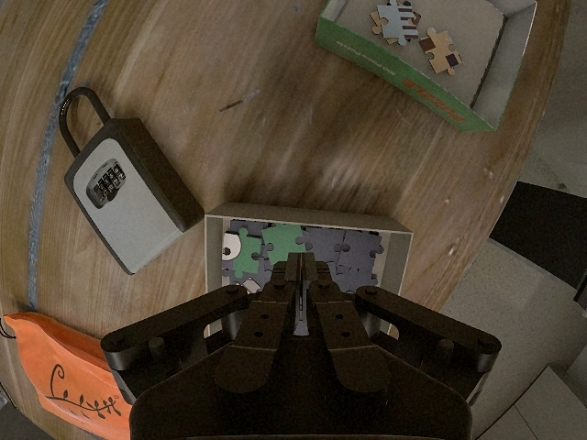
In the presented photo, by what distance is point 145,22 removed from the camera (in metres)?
0.206

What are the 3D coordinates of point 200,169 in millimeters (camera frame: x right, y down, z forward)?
(-81, -44, 242)

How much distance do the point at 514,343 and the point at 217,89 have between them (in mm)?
1999

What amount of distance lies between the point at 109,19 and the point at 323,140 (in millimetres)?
255

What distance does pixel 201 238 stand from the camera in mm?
258

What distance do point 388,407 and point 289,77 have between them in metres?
0.234

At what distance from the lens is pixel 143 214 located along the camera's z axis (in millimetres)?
211

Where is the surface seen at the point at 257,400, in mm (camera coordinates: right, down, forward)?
(-8, 38, 52)

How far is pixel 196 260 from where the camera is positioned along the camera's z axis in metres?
0.263

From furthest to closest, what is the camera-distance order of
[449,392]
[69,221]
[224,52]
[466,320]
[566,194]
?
[466,320]
[566,194]
[69,221]
[224,52]
[449,392]

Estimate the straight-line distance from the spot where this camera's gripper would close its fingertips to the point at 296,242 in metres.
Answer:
0.089

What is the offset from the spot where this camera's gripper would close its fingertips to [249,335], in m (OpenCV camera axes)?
(-0.016, 0.002, -0.078)

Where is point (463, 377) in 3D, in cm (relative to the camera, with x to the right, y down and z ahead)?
(5.0, 4.6, 6.6)

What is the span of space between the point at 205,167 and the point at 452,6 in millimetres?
277

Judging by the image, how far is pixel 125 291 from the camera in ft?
0.904

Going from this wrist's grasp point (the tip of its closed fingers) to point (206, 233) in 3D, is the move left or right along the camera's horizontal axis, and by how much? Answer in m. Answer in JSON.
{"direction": "left", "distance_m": 0.067}

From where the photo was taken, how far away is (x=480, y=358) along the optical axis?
65mm

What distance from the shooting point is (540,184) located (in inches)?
42.42

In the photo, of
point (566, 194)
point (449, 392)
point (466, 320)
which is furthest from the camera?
point (466, 320)

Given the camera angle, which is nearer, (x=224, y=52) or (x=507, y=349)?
(x=224, y=52)

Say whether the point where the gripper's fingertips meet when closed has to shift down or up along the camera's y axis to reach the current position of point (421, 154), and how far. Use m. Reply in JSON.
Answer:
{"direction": "up", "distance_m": 0.086}

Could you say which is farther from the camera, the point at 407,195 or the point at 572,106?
the point at 572,106

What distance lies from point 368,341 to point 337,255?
0.575 ft

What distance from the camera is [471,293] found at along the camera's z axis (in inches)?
48.19

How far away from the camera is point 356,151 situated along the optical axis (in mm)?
236

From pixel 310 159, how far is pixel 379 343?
0.168 metres

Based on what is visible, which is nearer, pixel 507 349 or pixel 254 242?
pixel 254 242
